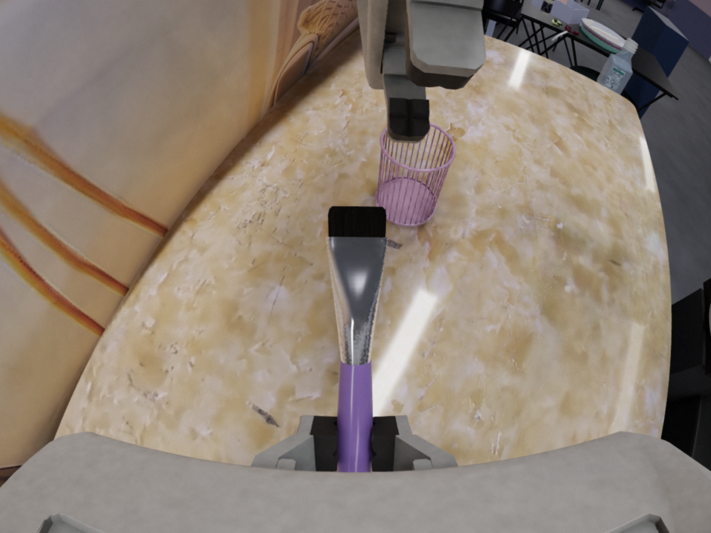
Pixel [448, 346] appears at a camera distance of 334mm.
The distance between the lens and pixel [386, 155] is 316mm.
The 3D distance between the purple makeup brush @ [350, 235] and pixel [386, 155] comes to 224mm.
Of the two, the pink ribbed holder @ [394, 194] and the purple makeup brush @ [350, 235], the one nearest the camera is the purple makeup brush.
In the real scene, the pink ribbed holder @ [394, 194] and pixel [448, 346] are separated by 196mm, point to point.
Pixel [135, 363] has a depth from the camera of 316mm.
